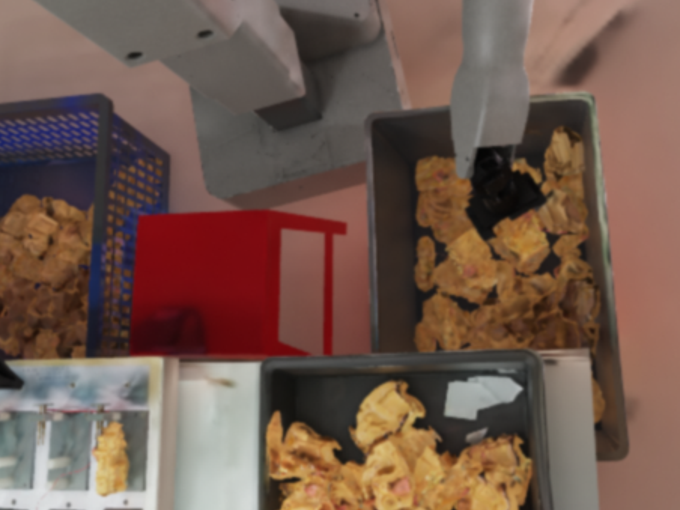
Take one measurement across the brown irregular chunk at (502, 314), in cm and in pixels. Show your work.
True size ≈ 11.0 cm
Opposite edges: (472, 324), (532, 306)
Apparent size = sqrt((532 - 472)^2 + (324 - 306)^2) = 63 px
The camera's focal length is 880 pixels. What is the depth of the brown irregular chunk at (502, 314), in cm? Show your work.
Distance = focal length * true size / apparent size = 880 * 11.0 / 63 = 153.7 cm
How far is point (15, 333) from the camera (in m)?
2.31
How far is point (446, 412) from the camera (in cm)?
133.1
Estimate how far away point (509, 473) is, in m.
1.24
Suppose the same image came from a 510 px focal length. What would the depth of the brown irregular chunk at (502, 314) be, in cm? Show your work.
Distance = focal length * true size / apparent size = 510 * 11.0 / 63 = 89.0 cm
